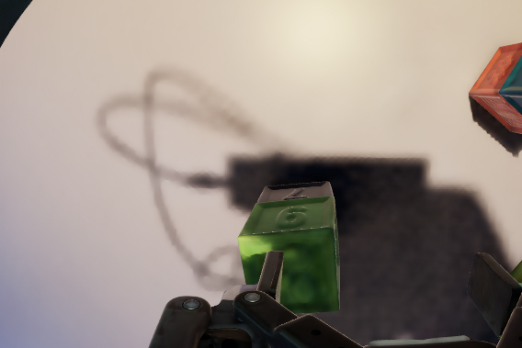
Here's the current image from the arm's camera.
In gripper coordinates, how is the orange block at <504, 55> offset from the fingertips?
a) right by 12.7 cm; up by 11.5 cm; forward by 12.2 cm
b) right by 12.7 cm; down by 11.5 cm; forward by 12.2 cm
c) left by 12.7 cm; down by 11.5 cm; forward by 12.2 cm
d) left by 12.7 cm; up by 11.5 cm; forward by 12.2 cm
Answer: a)
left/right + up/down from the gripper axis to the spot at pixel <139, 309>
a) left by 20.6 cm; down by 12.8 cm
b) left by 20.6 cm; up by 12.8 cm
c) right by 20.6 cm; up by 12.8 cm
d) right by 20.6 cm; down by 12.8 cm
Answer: a)
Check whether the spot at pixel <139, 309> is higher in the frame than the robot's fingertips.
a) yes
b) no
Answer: b)
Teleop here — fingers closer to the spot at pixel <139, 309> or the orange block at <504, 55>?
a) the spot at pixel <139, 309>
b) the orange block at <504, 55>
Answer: b)
